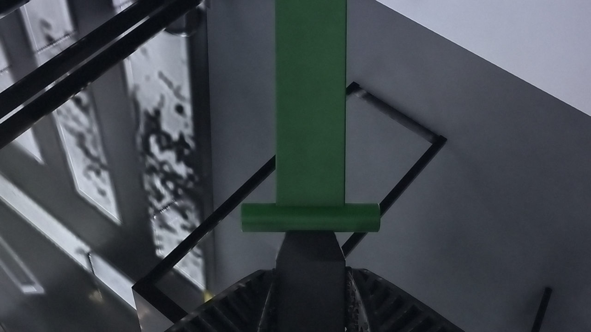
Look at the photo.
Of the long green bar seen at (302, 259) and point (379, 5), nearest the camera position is the long green bar seen at (302, 259).
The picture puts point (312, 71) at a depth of 137 millimetres.
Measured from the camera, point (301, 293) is 140 millimetres away.
